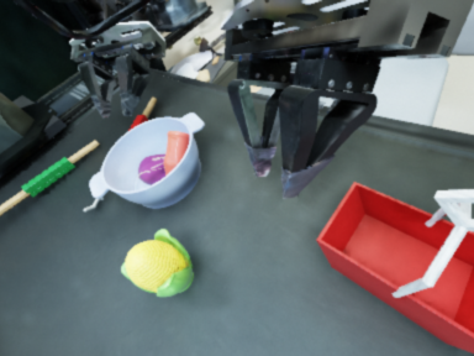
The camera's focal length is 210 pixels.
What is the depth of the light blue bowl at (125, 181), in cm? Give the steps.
Physical size ≈ 12.4 cm
Opposite edges: (107, 155), (199, 162)
Size in pixels = sqrt((199 - 107)^2 + (162 - 155)^2) = 92 px
Distance = focal length * physical size / size in pixels = 210 * 12.4 / 92 = 28.3 cm
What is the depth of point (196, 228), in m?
0.246
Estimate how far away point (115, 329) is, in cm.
20.6
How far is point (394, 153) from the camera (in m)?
0.235
